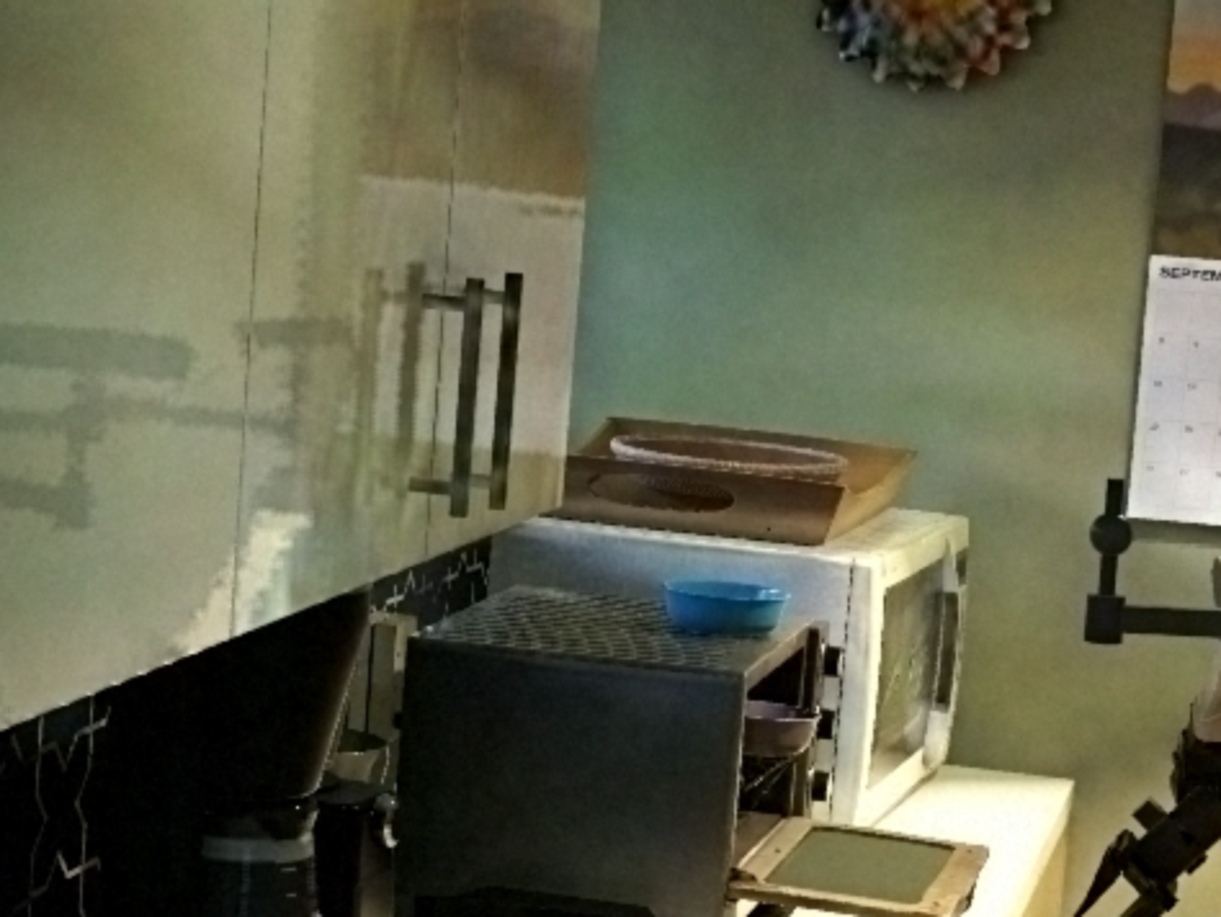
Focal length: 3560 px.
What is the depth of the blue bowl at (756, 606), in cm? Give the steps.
Actual size ≈ 10.4 cm
Edges: (667, 603), (782, 614)
Apparent size = √((782 - 667)² + (614 - 603)²) = 116 px
Depth = focal length · actual size / apparent size = 3560 · 10.4 / 116 = 319.2 cm
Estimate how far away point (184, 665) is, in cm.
245.6
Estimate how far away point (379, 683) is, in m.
3.404
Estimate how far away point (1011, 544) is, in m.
4.110
